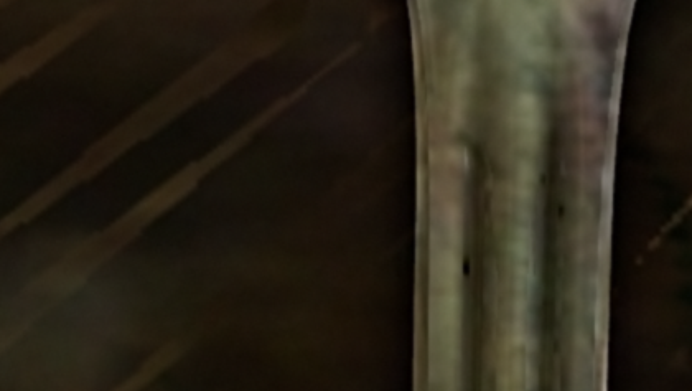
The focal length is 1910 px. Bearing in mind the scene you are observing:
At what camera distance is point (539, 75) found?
0.402 feet

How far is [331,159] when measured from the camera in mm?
144

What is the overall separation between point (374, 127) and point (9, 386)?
0.109 feet

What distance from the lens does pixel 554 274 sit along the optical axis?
0.123 metres

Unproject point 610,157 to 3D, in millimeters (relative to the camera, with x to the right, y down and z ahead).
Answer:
(17, -2, 123)

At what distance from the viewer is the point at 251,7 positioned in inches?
5.74

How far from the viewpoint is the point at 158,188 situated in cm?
14.5

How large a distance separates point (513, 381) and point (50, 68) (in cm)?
4.7

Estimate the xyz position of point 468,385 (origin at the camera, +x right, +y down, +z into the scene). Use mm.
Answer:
(8, 12, 123)

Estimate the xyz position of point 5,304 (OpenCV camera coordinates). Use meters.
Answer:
(-0.025, 0.008, 0.145)

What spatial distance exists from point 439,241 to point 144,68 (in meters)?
0.034

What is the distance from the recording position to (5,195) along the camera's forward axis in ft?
0.479

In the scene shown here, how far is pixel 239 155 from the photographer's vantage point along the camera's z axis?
0.145m

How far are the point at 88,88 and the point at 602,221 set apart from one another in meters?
0.044

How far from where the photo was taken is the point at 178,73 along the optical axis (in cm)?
14.6

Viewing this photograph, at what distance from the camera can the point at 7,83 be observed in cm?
14.7
